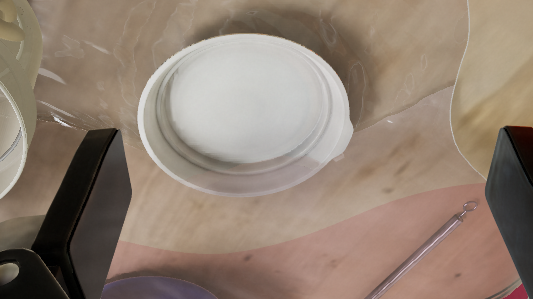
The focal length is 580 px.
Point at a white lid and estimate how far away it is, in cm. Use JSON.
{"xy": [247, 107], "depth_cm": 27.6}
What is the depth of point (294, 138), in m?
0.292
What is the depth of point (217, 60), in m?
0.259
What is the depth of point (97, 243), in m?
0.115
